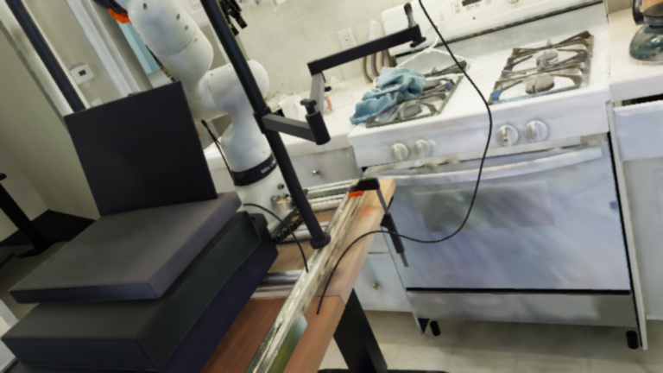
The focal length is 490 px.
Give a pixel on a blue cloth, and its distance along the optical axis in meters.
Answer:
[414, 87], 1.640 meters

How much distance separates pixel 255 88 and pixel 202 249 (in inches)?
12.43

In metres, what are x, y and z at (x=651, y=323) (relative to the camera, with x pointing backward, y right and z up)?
(-1.666, 1.078, -0.461)

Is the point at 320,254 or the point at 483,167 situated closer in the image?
the point at 320,254

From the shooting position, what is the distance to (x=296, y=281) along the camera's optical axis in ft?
3.28

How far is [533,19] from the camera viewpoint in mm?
1735

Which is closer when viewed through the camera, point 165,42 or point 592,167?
point 165,42

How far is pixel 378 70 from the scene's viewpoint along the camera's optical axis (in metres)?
2.03

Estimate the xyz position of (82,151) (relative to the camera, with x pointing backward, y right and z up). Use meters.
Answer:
(-1.084, -0.546, 0.077)

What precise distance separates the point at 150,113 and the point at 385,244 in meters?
1.11

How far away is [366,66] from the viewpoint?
204.3cm

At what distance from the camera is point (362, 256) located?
1.08 m

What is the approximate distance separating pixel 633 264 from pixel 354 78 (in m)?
1.33

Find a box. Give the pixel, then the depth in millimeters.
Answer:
[72, 332], 783 millimeters

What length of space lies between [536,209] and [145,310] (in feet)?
3.67

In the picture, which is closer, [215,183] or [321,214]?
[321,214]

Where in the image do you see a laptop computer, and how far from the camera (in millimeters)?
(132, 240), 928 millimeters

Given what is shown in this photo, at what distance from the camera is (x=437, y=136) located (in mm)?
1469

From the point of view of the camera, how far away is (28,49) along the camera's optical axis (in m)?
2.55

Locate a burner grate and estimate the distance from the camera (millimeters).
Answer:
(580, 58), 1431 millimeters

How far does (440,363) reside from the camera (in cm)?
184.8
